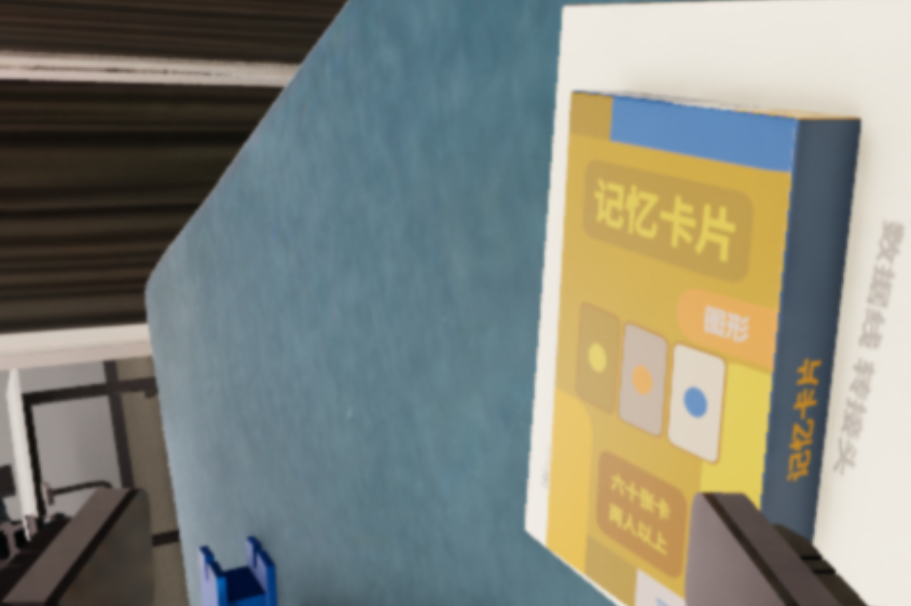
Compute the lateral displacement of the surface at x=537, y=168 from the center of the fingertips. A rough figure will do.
2 inches right
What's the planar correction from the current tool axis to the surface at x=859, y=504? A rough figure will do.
4 inches right / 1 inch down
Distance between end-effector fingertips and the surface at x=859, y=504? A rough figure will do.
5 inches
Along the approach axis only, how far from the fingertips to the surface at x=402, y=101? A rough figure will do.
16 inches
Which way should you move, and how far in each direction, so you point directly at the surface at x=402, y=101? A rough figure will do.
0 inches left / 3 inches up
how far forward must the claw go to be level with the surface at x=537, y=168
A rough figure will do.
11 inches
